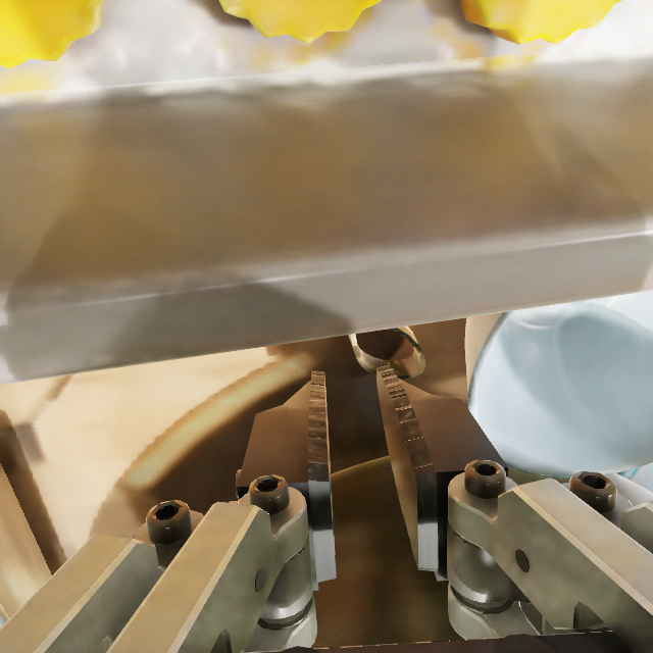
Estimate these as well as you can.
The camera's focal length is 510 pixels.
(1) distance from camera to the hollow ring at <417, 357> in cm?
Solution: I'd estimate 14.7cm.
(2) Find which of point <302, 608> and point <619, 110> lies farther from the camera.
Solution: point <619, 110>
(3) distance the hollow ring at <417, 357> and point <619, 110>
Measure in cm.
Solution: Just about 7.8cm.
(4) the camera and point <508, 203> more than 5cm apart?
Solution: yes
